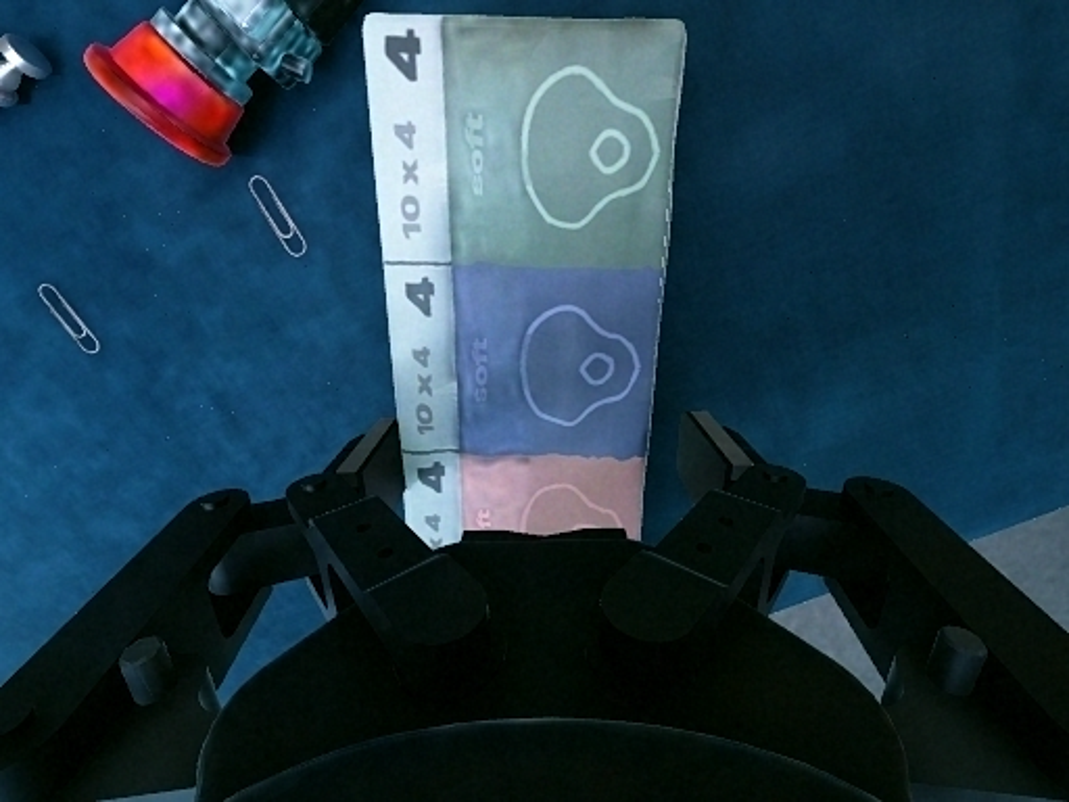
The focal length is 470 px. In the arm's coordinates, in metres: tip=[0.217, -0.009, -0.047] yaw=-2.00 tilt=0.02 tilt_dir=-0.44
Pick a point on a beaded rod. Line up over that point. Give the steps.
Beaded rod: pixel (24, 51)
Where the gripper would land: (542, 398)
Gap right in the image ≈ -0.157 m
Gap up in the image ≈ 0.119 m
Image right, in the arm's axes = (cos(yaw), sin(yaw)) = (cos(-2.00), sin(-2.00)) = (-0.416, -0.909)
Image up, in the arm's axes = (-sin(yaw), cos(yaw)) = (0.909, -0.416)
Move = gap right * image right + gap up * image up = -0.157 * (-0.416, -0.909) + 0.119 * (0.909, -0.416) = (0.173, 0.093) m
Target = tip + move = (0.217, -0.009) + (0.173, 0.093) = (0.390, 0.084) m
Length of the move = sqrt(0.173^2 + 0.093^2) = 0.196 m
Lined up before the move (within 0.02 m)? 0.196 >= 0.02, so no
